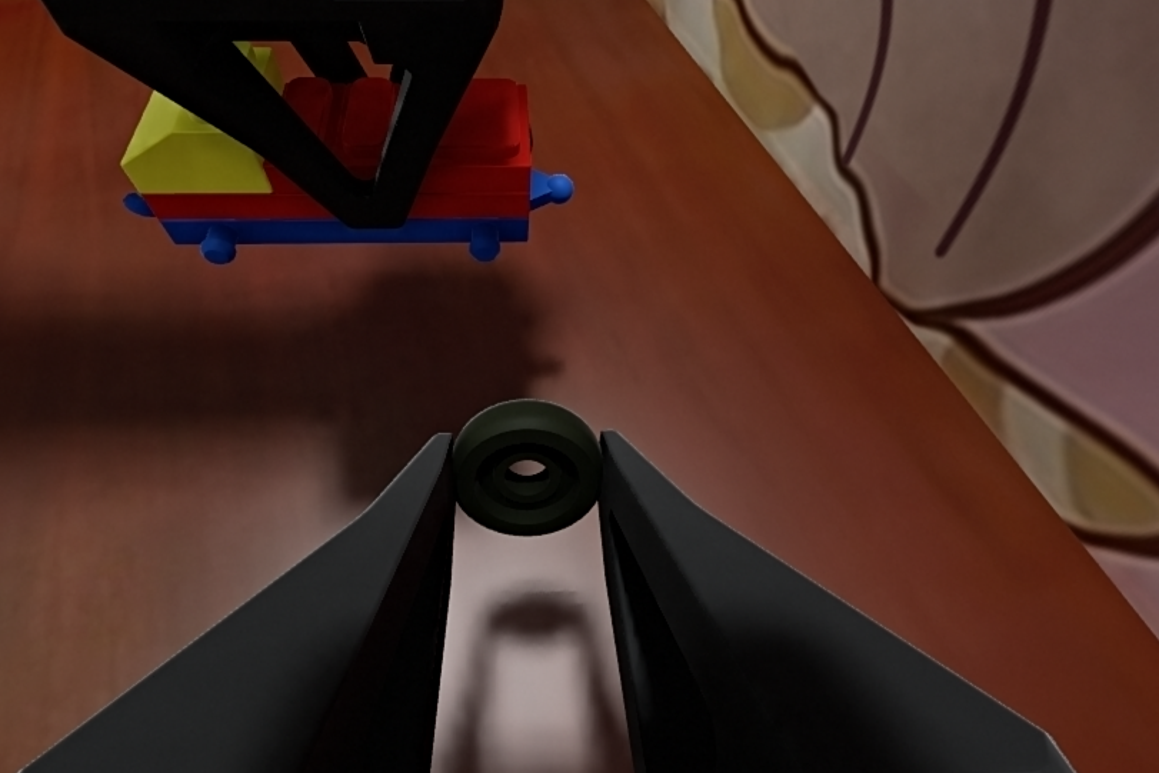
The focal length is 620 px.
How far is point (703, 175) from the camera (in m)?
0.326
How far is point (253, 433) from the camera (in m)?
0.239
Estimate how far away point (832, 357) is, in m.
0.266
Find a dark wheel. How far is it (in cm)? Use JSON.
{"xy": [480, 480], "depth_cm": 11.4}
